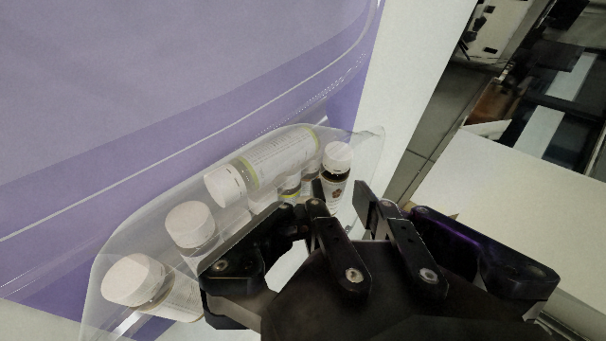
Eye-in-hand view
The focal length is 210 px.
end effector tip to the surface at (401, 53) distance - 194 mm.
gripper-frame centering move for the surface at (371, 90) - Right: 52 mm; up: 78 mm.
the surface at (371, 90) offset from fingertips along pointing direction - 98 mm.
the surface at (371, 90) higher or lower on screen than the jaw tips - Higher.
